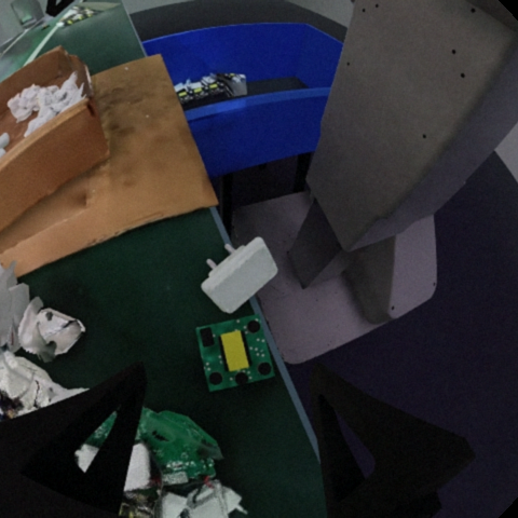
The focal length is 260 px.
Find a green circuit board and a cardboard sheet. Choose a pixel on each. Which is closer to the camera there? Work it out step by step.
Green circuit board: at (246, 346), depth ≈ 15.6 cm
Cardboard sheet: at (89, 210), depth ≈ 21.2 cm
Depths: 15.6 < 21.2
Closer: green circuit board
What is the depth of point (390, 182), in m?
0.246
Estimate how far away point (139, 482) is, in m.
0.096
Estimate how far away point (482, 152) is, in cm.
17.9
